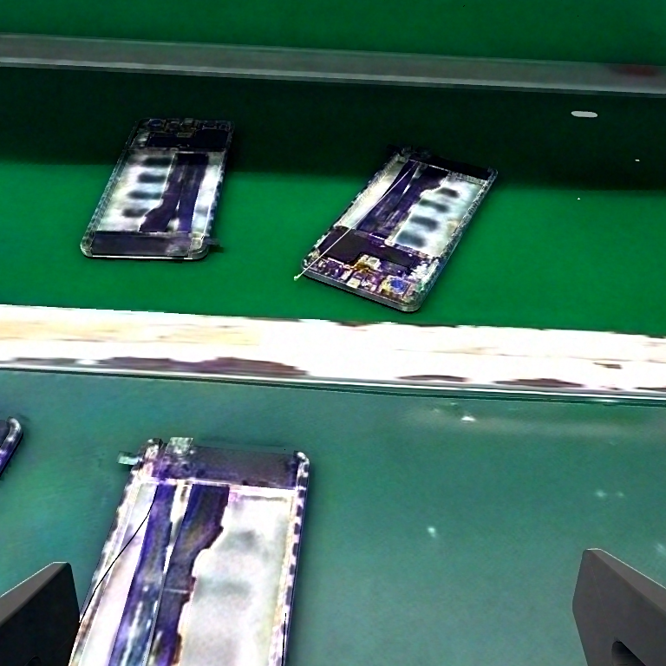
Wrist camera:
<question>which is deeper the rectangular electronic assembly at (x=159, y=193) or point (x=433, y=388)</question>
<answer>It would be the rectangular electronic assembly at (x=159, y=193).</answer>
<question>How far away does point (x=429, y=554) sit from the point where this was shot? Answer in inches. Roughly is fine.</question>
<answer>Depth: 10 in.</answer>
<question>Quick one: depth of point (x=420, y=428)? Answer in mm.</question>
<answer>About 294 mm.</answer>
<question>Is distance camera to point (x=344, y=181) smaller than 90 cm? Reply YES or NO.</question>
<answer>YES</answer>
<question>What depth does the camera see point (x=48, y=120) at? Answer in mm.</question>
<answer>488 mm from the camera.</answer>
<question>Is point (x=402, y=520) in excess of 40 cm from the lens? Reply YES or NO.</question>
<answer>NO</answer>
